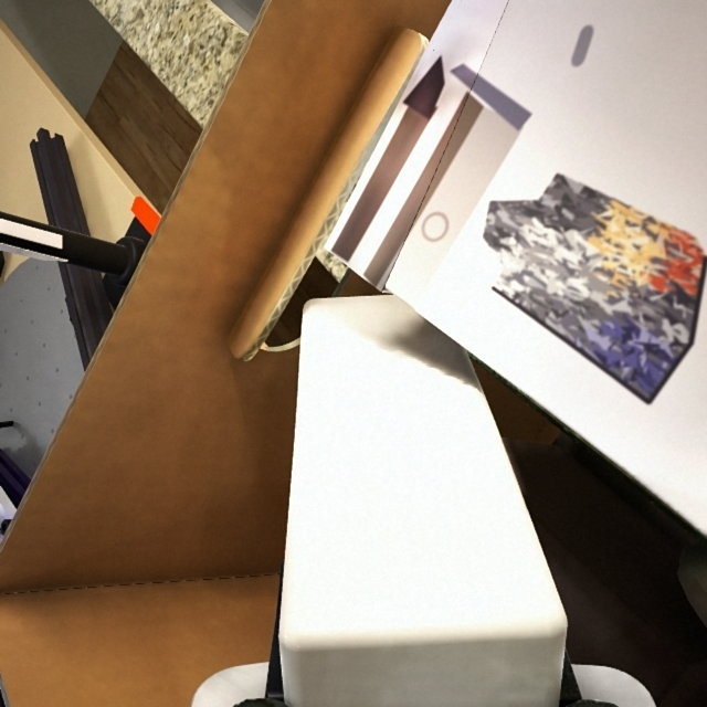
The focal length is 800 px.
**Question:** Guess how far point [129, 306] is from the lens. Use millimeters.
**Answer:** Around 217mm.

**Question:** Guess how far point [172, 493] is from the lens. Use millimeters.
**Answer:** Around 270mm.

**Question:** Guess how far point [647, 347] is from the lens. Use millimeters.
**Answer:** Around 146mm.

